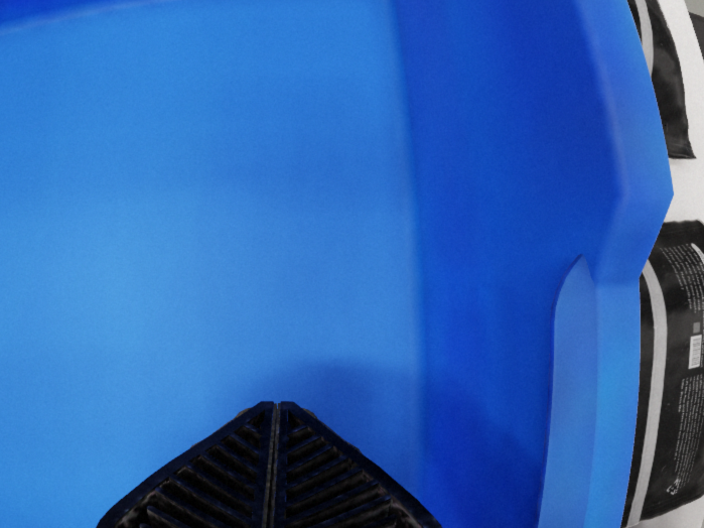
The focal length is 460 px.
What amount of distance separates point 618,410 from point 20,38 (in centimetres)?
20.7

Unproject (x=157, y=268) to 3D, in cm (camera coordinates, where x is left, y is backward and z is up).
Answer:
(5.6, -12.6, -0.2)

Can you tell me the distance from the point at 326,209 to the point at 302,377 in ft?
0.16

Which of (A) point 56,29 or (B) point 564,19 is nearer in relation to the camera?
(B) point 564,19

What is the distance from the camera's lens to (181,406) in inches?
4.94

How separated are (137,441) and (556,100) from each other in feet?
0.46

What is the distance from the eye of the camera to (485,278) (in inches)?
3.61

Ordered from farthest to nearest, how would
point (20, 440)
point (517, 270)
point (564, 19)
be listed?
point (20, 440)
point (517, 270)
point (564, 19)

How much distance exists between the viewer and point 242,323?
0.418 ft

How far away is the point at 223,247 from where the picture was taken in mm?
128

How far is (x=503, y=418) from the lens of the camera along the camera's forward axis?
8.7 centimetres

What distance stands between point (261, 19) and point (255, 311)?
0.09 metres

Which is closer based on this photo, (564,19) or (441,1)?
(564,19)

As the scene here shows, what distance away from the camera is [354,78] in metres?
0.13

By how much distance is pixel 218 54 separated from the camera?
129 mm

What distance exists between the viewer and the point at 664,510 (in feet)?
0.51

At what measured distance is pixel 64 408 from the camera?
12.3 centimetres

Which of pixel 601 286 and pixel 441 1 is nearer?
pixel 601 286

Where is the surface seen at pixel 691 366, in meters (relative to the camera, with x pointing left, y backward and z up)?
(-0.143, -0.155, -0.045)

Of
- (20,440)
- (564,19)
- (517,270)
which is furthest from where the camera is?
(20,440)

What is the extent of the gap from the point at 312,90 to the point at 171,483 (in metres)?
0.11

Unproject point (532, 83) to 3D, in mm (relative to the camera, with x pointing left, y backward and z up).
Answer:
(-32, -72, 30)

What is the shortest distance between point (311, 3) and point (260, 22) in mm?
18
